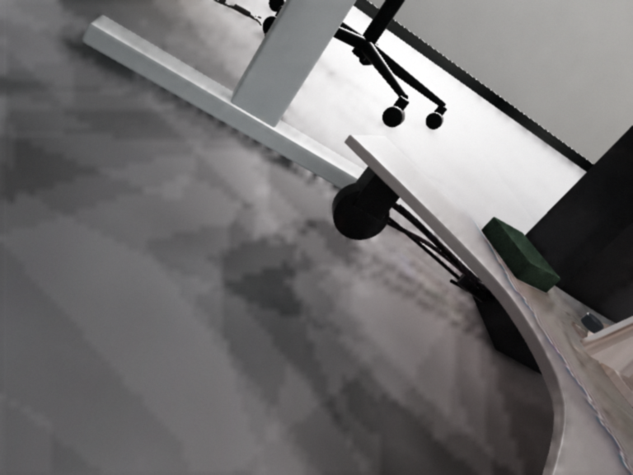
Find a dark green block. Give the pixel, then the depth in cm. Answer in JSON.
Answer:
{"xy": [505, 242], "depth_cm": 67.8}

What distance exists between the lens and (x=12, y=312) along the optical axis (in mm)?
375

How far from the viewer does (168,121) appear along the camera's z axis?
74.0cm

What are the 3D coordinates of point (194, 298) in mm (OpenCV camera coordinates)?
(-111, 55, 495)

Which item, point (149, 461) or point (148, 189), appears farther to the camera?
point (148, 189)

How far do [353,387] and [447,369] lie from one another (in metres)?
0.183

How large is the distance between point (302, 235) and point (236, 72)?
0.511 meters

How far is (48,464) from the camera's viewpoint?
1.026 feet

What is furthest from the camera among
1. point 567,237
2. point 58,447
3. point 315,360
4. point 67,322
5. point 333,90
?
point 333,90

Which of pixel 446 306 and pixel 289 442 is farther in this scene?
pixel 446 306

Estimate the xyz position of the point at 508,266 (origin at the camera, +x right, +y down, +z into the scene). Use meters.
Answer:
(0.231, 0.035, 0.662)

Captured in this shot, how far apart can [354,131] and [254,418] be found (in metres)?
0.928

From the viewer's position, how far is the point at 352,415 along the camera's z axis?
498 millimetres

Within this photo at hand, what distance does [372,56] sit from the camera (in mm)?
1642

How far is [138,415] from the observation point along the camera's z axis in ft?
1.216

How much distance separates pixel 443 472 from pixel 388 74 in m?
1.259

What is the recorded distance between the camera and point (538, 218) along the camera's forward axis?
1763mm

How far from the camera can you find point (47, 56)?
0.682m
